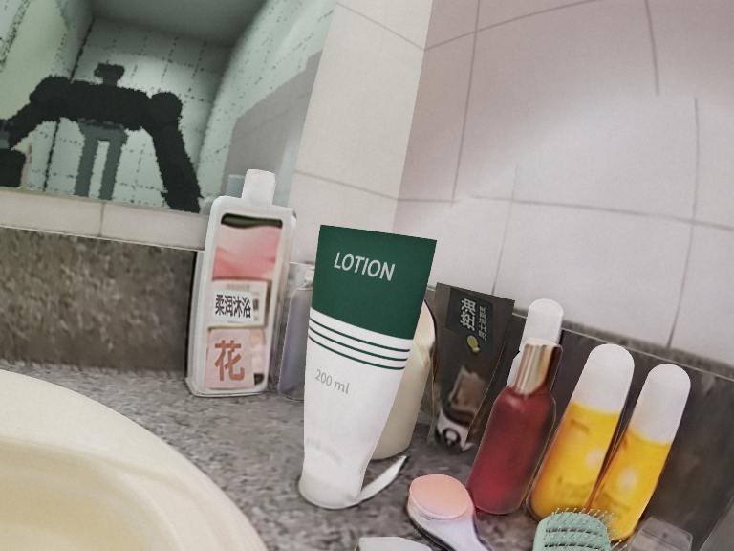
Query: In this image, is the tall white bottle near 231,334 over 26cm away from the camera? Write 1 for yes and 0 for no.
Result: 1
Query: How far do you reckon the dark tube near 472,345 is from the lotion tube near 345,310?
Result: around 14.9cm
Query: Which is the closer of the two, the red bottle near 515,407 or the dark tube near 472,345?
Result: the red bottle
